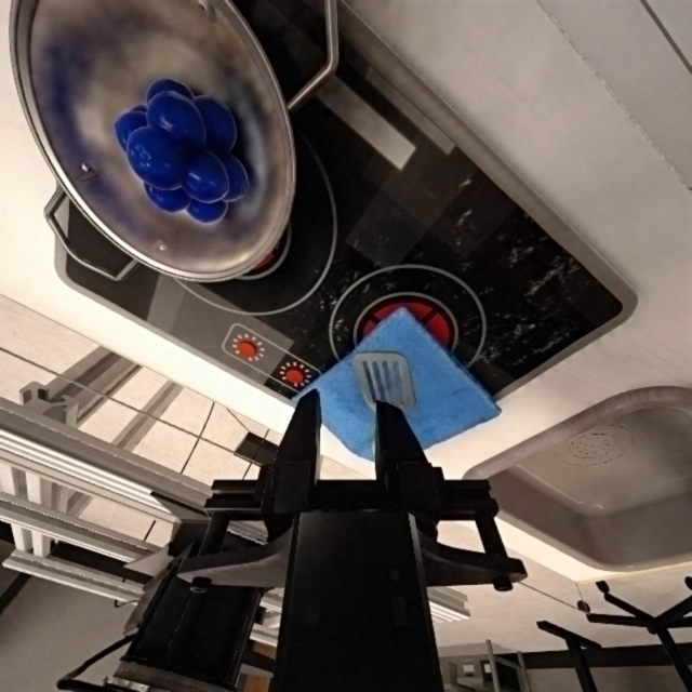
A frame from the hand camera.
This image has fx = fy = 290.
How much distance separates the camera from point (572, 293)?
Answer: 14.5 centimeters
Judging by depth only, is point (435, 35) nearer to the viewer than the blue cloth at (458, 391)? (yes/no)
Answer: yes
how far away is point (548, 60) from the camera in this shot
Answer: 10.2 centimeters
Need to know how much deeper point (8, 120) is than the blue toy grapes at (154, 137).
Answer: 4.0 centimeters
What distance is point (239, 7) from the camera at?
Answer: 10.1 centimeters
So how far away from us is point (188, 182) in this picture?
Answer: 10.7 centimeters
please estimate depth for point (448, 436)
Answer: 21.0 centimeters
